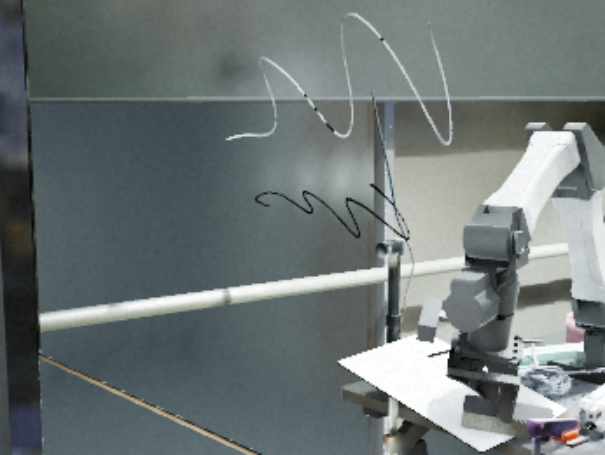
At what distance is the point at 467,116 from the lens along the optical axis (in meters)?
2.927

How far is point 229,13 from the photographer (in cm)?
229.8

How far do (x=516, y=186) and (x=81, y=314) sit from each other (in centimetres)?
105.2

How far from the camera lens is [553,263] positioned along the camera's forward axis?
10.507ft

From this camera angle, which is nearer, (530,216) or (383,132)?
(530,216)

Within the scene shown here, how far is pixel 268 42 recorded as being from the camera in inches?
93.05

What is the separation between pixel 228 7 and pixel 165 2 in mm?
153

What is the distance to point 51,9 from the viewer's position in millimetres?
2061

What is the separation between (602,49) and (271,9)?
116.0cm

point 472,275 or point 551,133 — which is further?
point 551,133

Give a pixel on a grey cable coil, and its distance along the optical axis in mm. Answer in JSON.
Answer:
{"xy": [549, 387], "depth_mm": 1672}

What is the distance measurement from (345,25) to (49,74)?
0.742m

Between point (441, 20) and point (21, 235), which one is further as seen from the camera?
point (441, 20)

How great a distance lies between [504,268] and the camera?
1394 millimetres

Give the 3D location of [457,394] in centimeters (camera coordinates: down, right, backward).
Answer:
(25.3, 23.4, -158.7)

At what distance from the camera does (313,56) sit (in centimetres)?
244.1

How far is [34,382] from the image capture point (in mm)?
1920

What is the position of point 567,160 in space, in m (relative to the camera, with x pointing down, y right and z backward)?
(-0.096, 0.380, -1.511)
